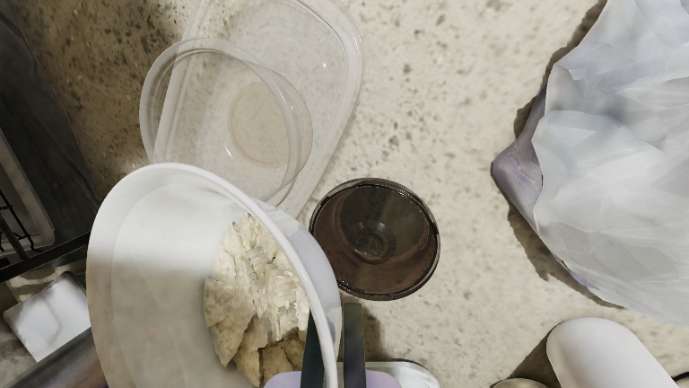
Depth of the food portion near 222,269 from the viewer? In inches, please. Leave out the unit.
7.3
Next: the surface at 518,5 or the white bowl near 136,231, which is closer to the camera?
white bowl near 136,231
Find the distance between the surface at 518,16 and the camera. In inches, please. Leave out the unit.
8.7
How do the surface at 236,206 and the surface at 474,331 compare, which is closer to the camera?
surface at 236,206
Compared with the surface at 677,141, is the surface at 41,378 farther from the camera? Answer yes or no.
yes
